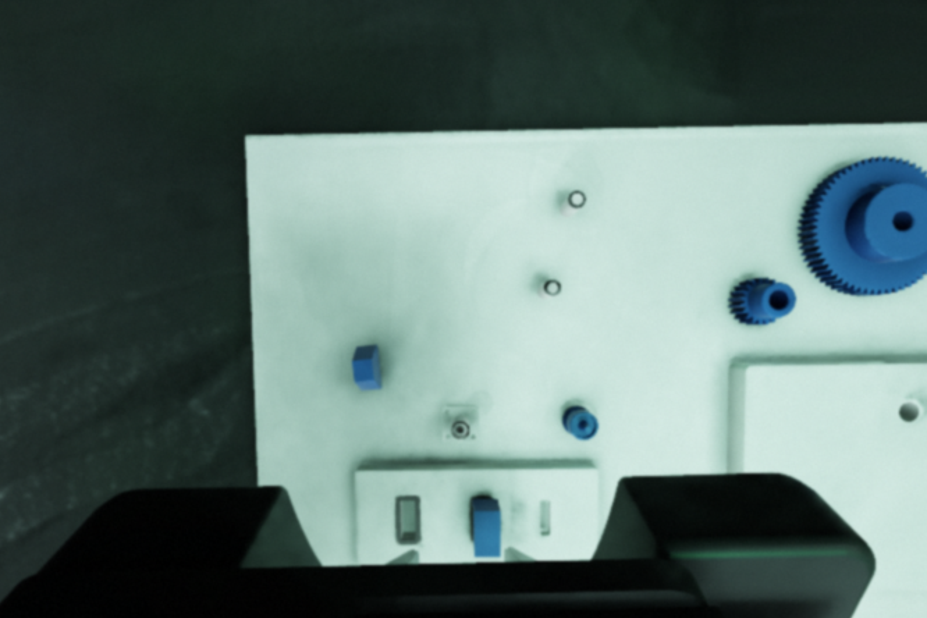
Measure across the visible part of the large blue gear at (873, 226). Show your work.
Physical size ≈ 6.1 cm
Edges: (860, 161), (887, 293)
Size in the image = √((887 - 860)² + (293 - 161)²) = 135 px
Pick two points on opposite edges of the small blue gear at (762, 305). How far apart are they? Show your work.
Physical size ≈ 2.1 cm
Edges: (758, 278), (765, 324)
Size in the image = √((765 - 758)² + (324 - 278)²) = 47 px
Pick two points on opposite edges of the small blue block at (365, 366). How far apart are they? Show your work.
Physical size ≈ 2.0 cm
Edges: (364, 345), (368, 389)
Size in the image = √((368 - 364)² + (389 - 345)²) = 44 px
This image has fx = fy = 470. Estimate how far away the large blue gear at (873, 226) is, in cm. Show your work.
Depth = focal length · physical size / size in the image = 470 · 6.1 / 135 = 21.2 cm
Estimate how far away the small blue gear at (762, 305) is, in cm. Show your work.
Depth = focal length · physical size / size in the image = 470 · 2.1 / 47 = 21.0 cm
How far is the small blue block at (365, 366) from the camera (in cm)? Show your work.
Depth = focal length · physical size / size in the image = 470 · 2.0 / 44 = 21.4 cm
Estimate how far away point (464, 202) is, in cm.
22.4
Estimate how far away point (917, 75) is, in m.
0.224
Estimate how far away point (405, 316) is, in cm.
22.7
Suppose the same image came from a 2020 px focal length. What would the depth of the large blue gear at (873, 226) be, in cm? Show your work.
Depth = focal length · physical size / size in the image = 2020 · 6.1 / 135 = 91.3 cm
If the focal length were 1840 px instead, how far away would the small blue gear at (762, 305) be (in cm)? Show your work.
Depth = focal length · physical size / size in the image = 1840 · 2.1 / 47 = 82.2 cm
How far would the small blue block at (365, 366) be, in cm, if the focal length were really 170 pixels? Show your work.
Depth = focal length · physical size / size in the image = 170 · 2.0 / 44 = 7.7 cm
